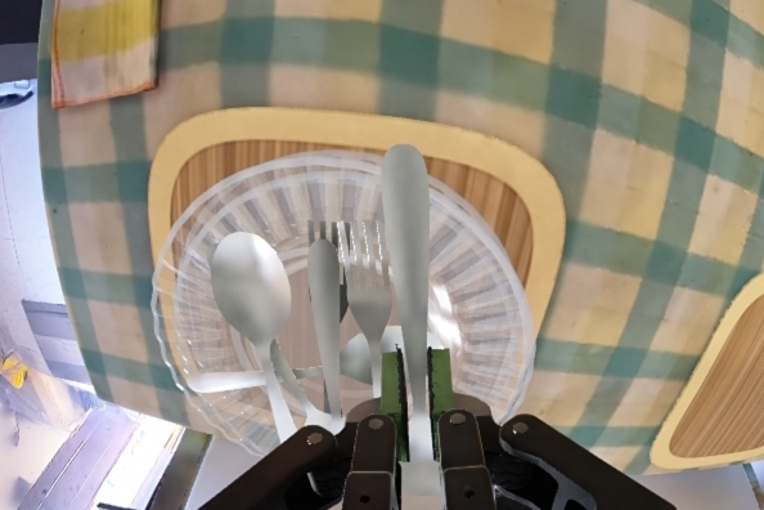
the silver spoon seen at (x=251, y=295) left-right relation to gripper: Left
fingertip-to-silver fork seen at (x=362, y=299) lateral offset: Left 1 inch
